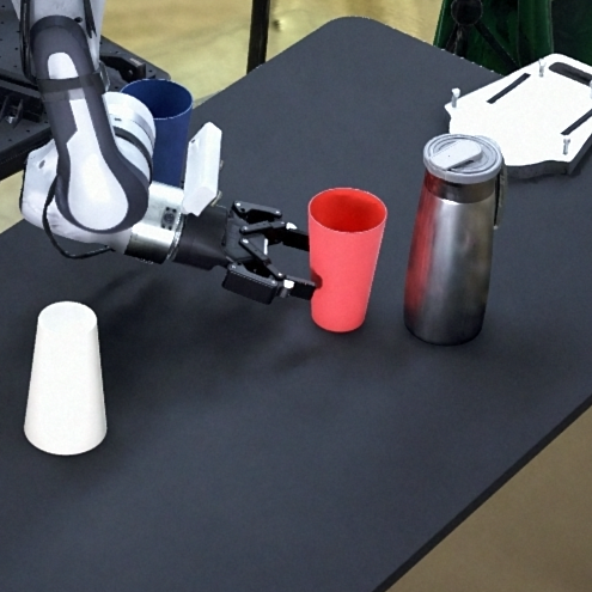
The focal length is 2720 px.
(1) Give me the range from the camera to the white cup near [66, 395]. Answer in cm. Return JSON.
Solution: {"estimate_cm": 285}
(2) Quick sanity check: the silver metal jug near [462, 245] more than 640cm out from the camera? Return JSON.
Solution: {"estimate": false}
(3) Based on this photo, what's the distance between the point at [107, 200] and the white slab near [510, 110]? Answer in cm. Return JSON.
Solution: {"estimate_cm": 75}
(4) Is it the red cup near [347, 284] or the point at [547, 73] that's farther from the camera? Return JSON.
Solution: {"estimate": "point at [547, 73]"}
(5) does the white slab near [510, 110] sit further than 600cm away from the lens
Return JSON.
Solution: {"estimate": false}
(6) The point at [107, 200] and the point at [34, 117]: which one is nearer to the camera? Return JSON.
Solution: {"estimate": "point at [107, 200]"}
